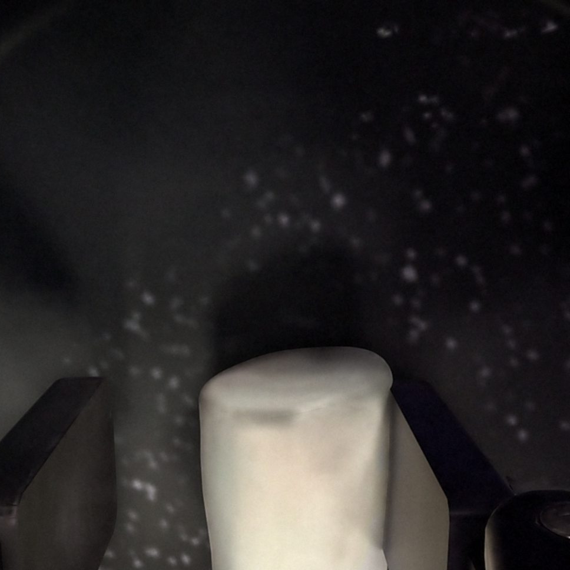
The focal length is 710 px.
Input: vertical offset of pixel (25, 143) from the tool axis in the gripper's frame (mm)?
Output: The gripper should go 41 mm up.
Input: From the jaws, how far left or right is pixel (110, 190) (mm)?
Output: Probably 20 mm left.
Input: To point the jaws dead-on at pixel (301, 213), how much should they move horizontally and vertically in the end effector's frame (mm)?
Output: It's 8 mm right and 31 mm up.
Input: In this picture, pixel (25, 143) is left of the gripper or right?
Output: That's left.
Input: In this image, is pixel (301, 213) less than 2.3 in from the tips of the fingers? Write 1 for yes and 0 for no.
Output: 1
